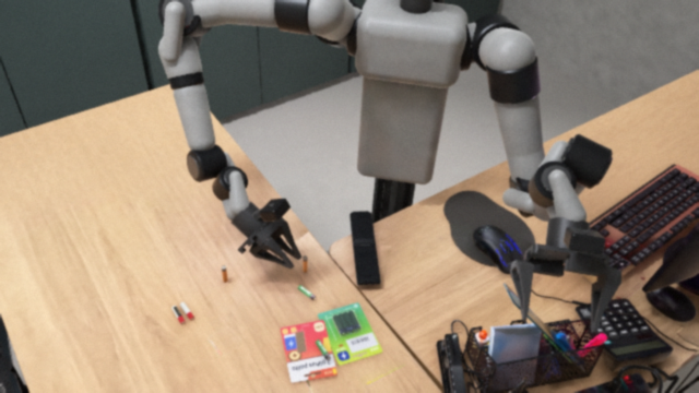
From the viewpoint of this photo, the black stapler located at (446, 346) is 4.0 feet away.
How much farther the black remote located at (364, 239) is than the spot at (481, 52) from the camera: 0.8 feet.
In this image, the depth of the green battery pack located at (350, 345) is roughly 4.2 feet.
From the viewpoint of this photo, the black mesh desk organizer located at (567, 373) is 4.1 feet away.
Measured point to point, the green battery pack located at (350, 345) and the red battery pack located at (308, 362) are 0.3 feet apart.
Between the spot at (220, 350) and the spot at (311, 91), the object deeper in the scene is the spot at (311, 91).
The Euclidean distance from the black stapler located at (446, 346) to the black mesh desk organizer located at (567, 373) measures 0.8 feet.
